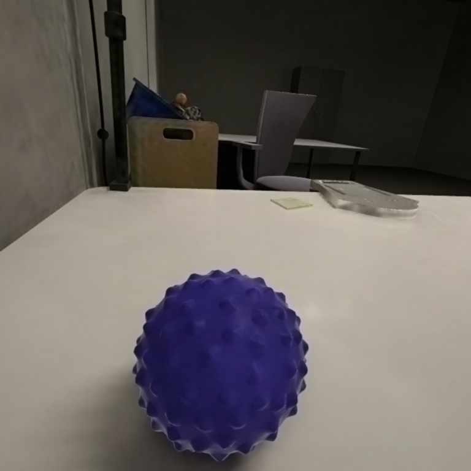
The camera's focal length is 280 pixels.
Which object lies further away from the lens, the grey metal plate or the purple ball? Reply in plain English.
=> The farther one is the grey metal plate.
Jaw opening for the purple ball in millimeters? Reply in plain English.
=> Around 78 millimetres, I'd say.
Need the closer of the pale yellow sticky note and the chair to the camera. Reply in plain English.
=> The pale yellow sticky note is the nearer one.
